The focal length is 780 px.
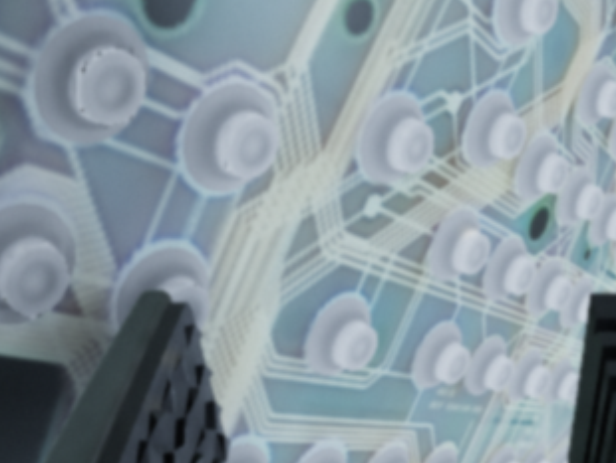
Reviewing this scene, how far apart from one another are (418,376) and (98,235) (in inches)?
2.73

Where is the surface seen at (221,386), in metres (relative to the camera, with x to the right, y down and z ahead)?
(-0.011, 0.020, 0.099)

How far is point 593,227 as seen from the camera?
159 mm

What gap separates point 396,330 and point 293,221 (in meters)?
0.033

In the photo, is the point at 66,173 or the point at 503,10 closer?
the point at 66,173

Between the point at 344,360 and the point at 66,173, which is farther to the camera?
the point at 344,360

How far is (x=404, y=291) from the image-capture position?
12.0cm

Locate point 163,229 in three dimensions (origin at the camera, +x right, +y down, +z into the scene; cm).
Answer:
(-1.6, 0.0, 8.5)

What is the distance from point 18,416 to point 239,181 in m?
0.036

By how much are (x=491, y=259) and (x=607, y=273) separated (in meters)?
0.055

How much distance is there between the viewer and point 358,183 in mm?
104

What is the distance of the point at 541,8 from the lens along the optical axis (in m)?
0.111

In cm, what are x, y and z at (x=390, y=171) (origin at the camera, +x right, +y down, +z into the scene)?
(1.1, -0.8, 10.5)

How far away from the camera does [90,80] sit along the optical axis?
67mm

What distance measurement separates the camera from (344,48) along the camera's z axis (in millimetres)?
94

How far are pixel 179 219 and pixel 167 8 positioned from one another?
0.023 metres

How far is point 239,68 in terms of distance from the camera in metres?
0.084

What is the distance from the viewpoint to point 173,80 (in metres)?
0.079

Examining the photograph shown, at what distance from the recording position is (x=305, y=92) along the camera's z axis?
0.301 ft

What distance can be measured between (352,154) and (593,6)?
0.061 metres
